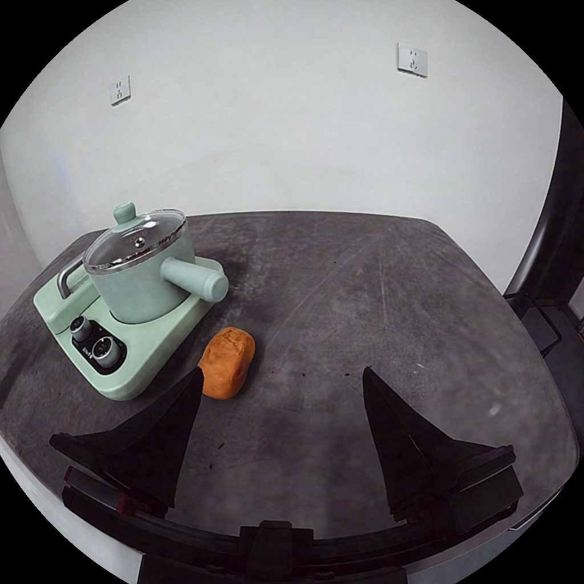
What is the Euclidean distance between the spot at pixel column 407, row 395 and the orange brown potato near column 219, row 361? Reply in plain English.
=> The distance is about 217 mm.
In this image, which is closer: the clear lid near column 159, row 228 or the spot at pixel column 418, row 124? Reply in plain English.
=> That's the clear lid near column 159, row 228.
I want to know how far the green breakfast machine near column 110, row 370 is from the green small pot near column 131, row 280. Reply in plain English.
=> Around 106 mm.
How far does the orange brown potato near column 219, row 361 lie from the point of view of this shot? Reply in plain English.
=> Somewhere near 214 mm.
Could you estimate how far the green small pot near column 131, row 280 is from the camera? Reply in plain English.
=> It's about 211 mm away.
